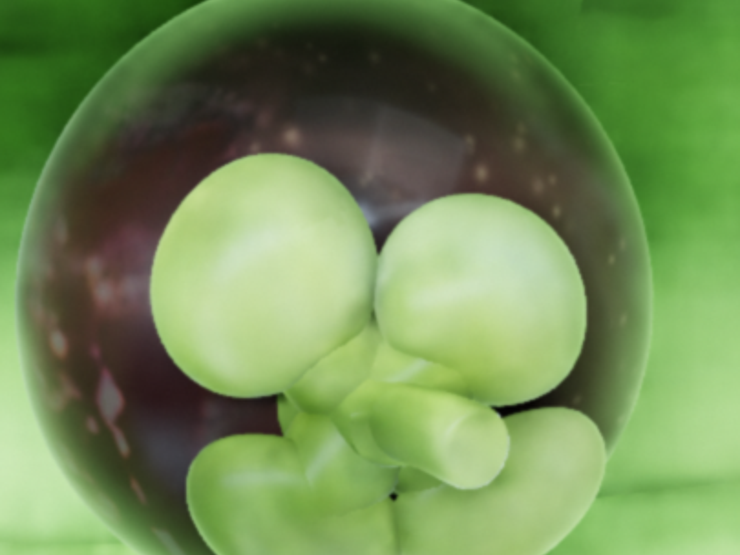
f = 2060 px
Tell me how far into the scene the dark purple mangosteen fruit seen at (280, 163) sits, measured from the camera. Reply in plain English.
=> Relative to the camera, the dark purple mangosteen fruit seen at (280, 163) sits at a depth of 17.4 centimeters.
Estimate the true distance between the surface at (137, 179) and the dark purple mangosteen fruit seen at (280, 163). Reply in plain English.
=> A straight line from the surface at (137, 179) to the dark purple mangosteen fruit seen at (280, 163) would be 1.9 centimeters long.
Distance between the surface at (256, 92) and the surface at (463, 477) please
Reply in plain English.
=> The direct distance between the surface at (256, 92) and the surface at (463, 477) works out to 4.1 centimeters.
